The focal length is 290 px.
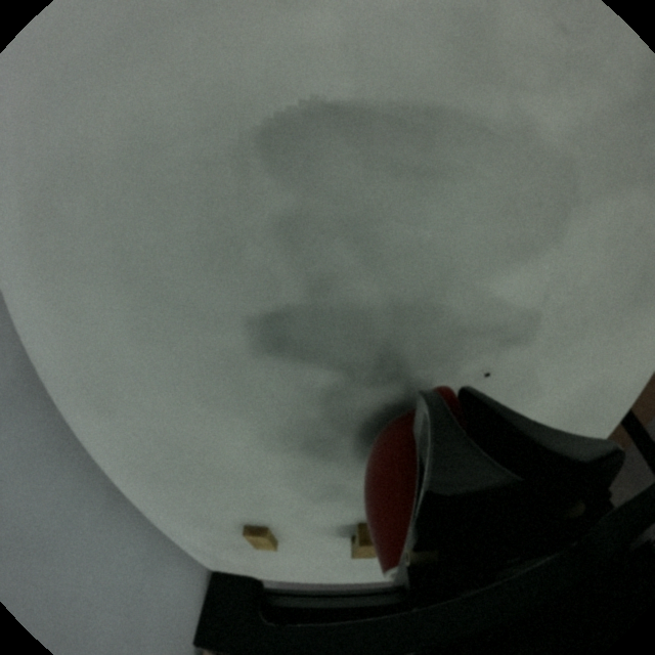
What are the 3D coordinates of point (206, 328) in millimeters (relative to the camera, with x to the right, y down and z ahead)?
(-59, 0, 135)

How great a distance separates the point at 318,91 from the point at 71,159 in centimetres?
11.9

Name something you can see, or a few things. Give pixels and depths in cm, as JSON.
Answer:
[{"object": "wooden block", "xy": [260, 537], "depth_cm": 25.9}]

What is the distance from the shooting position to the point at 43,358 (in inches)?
5.94

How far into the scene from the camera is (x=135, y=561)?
0.28 m

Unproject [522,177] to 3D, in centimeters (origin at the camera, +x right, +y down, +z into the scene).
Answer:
(8.2, -6.3, 9.4)

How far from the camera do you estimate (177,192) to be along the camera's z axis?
10.0 centimetres

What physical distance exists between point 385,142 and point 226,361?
12.5 cm

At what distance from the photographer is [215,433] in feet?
0.58

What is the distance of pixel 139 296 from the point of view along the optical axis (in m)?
0.12

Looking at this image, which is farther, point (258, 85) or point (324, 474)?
point (324, 474)

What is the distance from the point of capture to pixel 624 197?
0.290 feet

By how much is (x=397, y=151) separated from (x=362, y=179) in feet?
0.06

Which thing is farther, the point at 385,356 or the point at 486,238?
the point at 385,356

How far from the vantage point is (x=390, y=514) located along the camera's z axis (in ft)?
0.37

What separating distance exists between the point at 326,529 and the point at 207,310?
0.28 m

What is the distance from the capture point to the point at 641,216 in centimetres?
9.2

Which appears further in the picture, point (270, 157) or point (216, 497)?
point (216, 497)
